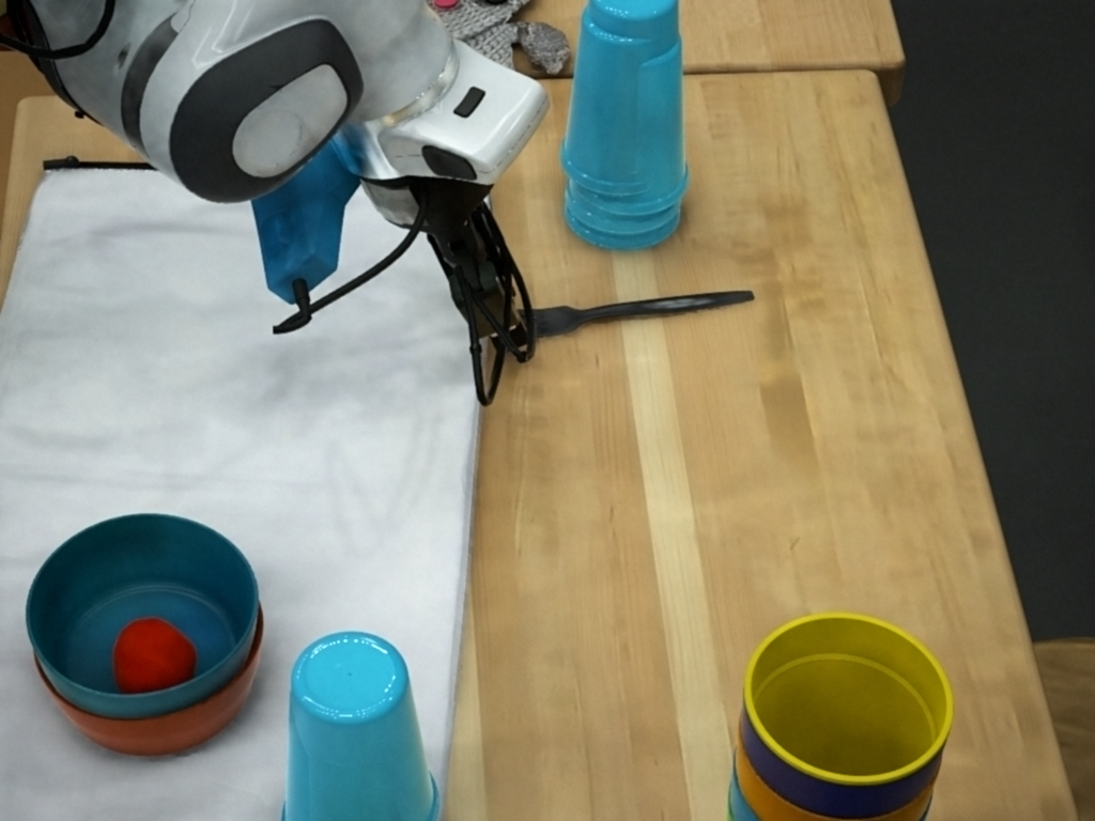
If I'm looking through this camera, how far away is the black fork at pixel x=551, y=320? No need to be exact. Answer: 5 feet.
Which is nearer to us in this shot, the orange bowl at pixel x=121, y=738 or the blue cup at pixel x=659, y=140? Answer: The orange bowl.
